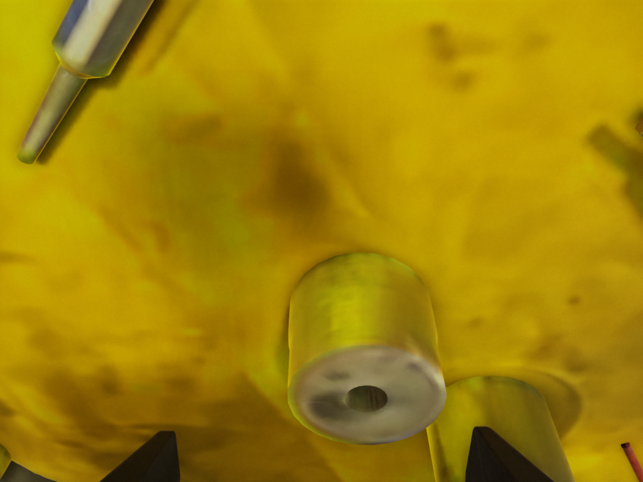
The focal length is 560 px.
Q1. What depth does the camera see the point at (633, 311) at? (in m) Number only.
A1. 0.127

Q2. Given the red straw seen at (640, 474) and the point at (382, 207), return the one farther from the camera.
A2. red straw seen at (640, 474)

Q3. what is distance between the red straw seen at (640, 474) and the point at (44, 480)
(in m) Number only.
A3. 0.190

Q4. Between the point at (633, 311) and the point at (456, 82), what's the distance? (in m) Number only.
A4. 0.071

Q5. How big is the depth gap between the point at (441, 240) and the point at (456, 82)? (in m) Number only.
A5. 0.021

Q6. The point at (478, 466) is it farther from camera than the point at (44, 480)?
A6. no

